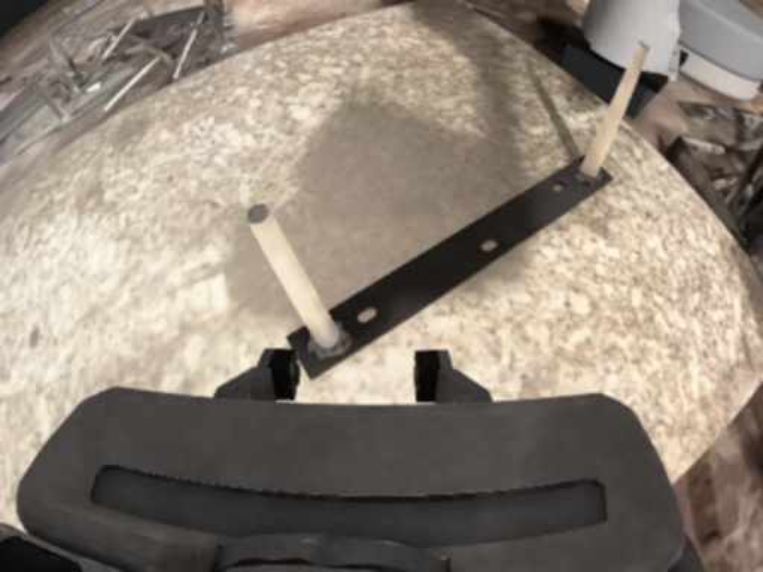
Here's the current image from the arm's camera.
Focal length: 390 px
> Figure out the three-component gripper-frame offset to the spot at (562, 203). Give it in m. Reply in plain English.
0.175 m to the right, 0.040 m up and 0.179 m forward to reach the spot at (562, 203).
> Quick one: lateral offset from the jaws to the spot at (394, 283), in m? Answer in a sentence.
My estimate is 0.021 m to the right.
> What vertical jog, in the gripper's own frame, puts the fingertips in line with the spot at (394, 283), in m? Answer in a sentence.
The up/down move of the end effector in its own frame that lines it up with the spot at (394, 283) is 0.017 m down.
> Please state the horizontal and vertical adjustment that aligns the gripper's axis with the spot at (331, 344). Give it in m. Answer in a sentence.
The alignment correction needed for the spot at (331, 344) in gripper coordinates is 0.023 m to the left and 0.045 m down.
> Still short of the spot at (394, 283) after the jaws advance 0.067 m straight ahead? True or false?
true
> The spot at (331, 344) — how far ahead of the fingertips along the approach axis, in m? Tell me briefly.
0.084 m along the approach axis.
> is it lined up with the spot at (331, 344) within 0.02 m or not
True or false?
false
